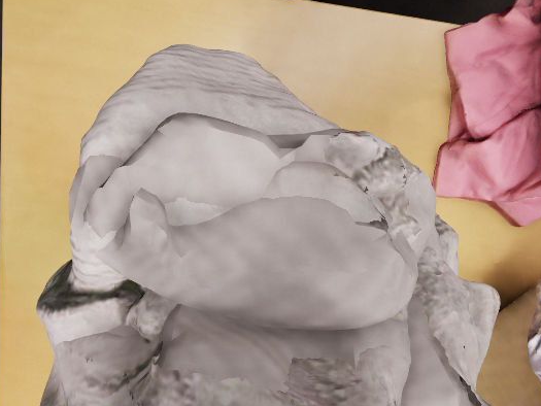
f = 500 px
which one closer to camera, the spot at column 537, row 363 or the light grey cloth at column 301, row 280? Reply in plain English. Closer: the light grey cloth at column 301, row 280
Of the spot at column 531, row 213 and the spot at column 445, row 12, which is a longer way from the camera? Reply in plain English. the spot at column 445, row 12
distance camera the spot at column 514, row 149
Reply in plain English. It's roughly 42.9 cm from the lens.
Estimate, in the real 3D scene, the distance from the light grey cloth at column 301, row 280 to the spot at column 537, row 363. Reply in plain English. Just about 30.9 cm.
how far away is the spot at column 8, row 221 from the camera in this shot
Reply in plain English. Somewhere near 48.8 cm.
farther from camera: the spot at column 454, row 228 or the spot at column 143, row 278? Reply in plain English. That's the spot at column 454, row 228.
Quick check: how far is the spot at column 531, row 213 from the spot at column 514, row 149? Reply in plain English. Approximately 7.3 cm.
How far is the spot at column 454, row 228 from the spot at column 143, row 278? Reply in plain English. approx 41.2 cm
